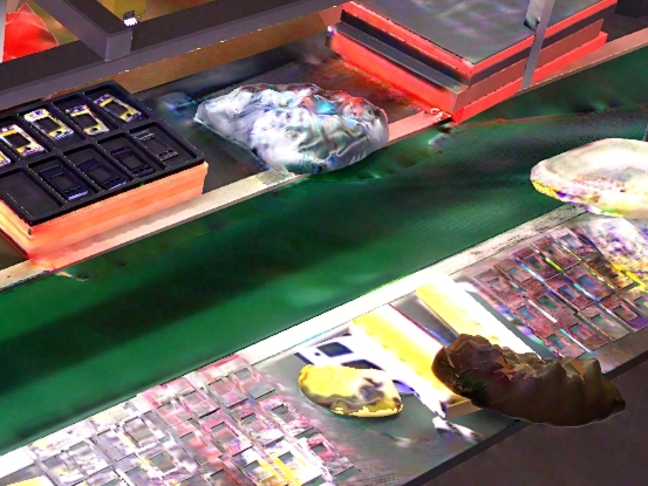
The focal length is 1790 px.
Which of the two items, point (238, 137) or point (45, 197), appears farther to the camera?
point (238, 137)

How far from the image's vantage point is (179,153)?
3.812 metres

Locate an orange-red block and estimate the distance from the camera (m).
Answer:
(4, 226), 3.609 m

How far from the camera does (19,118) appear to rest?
3792mm

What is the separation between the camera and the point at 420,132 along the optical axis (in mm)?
4207

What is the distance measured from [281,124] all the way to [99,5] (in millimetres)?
1721

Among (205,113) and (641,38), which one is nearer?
(205,113)

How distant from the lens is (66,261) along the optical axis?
3593mm

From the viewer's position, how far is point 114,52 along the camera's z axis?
7.380 ft

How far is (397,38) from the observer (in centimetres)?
426.0

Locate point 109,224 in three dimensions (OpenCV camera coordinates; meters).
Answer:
(-0.442, -0.039, 3.695)

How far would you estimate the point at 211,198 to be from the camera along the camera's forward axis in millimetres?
3842

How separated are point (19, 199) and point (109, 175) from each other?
21.0cm

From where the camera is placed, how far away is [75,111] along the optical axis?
3.859 meters

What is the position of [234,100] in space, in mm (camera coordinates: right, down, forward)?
(-202, -325, 4073)

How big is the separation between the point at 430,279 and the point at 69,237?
0.750m

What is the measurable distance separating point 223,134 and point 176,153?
257mm

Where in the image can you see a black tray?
(14, 191)
